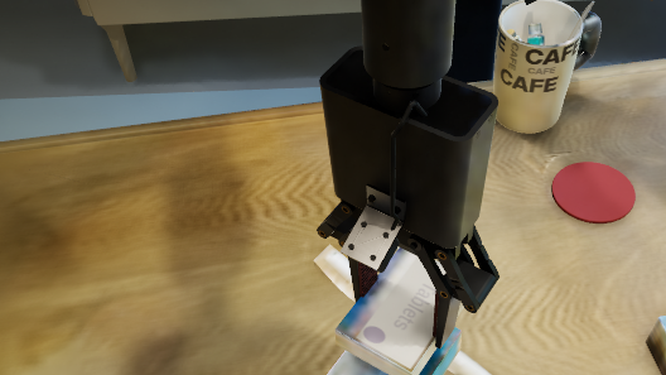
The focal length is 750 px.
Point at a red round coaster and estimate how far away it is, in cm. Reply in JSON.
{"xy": [590, 183], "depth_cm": 82.8}
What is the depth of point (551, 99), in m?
0.846
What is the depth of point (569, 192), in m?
0.821
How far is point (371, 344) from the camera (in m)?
0.559
